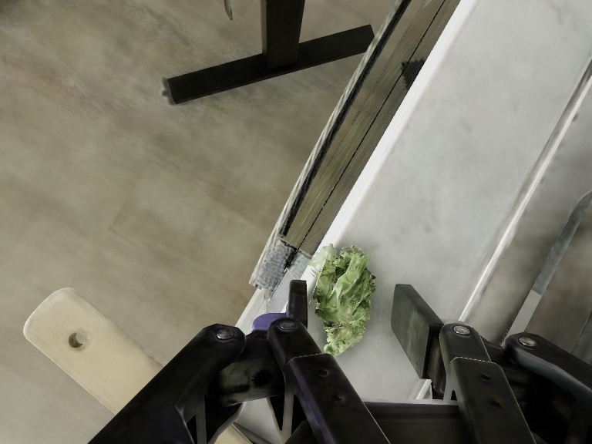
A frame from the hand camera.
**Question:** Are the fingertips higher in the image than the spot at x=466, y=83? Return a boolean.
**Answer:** False

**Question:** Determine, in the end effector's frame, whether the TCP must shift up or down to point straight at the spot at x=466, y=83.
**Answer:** up

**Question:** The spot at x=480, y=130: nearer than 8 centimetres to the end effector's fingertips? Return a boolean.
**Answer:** False

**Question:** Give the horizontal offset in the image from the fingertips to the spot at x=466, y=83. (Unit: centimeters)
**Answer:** right by 6.5

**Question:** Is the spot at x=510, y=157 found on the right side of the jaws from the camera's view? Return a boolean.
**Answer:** True

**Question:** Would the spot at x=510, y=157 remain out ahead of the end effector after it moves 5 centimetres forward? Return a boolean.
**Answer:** False

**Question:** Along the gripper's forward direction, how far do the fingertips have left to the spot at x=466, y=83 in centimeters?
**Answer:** 4.9

